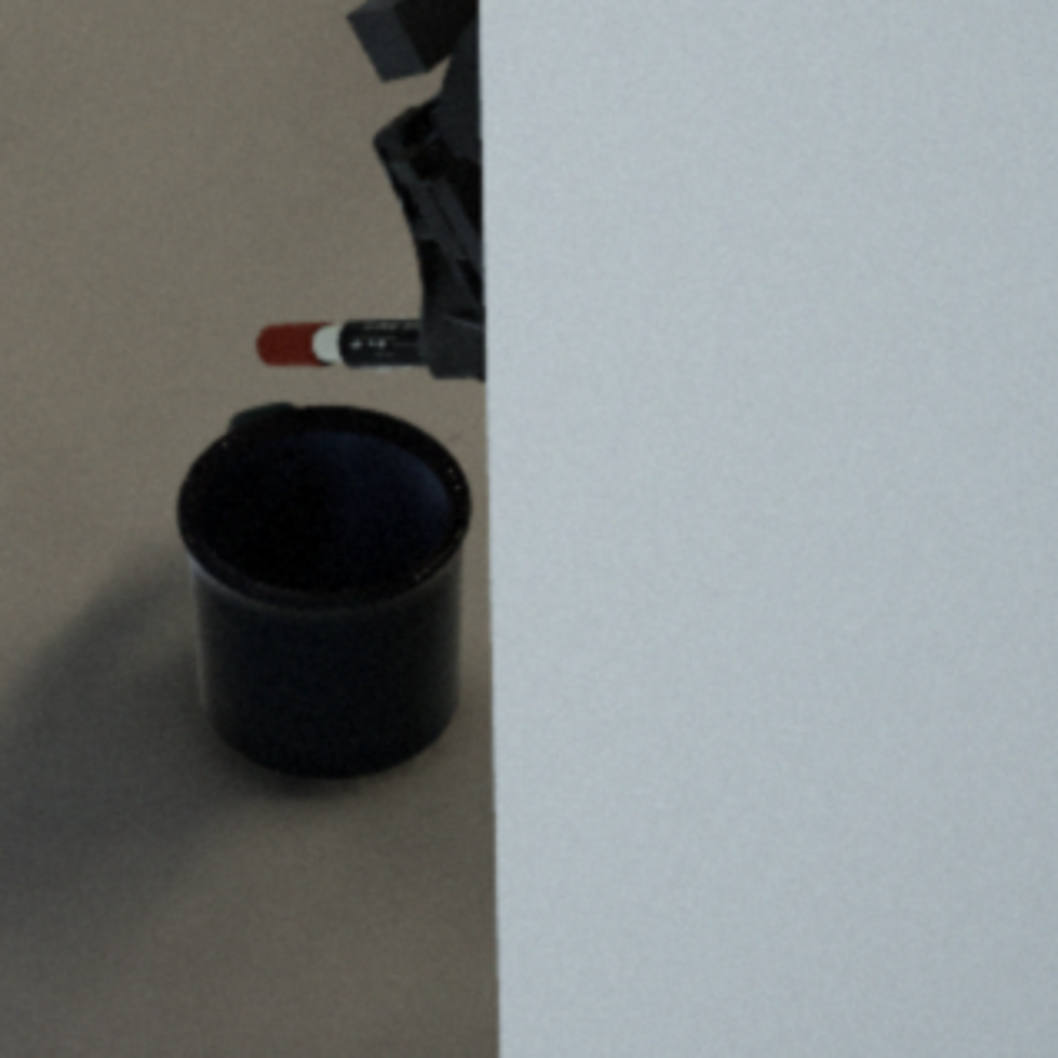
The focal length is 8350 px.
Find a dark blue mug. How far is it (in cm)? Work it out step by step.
Pixel: (331, 567)
Opposite edges: (310, 778), (329, 406)
Span in the image = √((329 - 310)² + (778 - 406)²) = 372 px
Actual span ≈ 13.3 cm
Depth = focal length · actual span / span in the image = 8350 · 13.3 / 372 = 298.5 cm
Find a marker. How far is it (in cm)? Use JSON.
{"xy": [347, 347], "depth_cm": 287.5}
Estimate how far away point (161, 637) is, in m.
3.034
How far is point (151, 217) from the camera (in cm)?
321.0
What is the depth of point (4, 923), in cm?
292.8
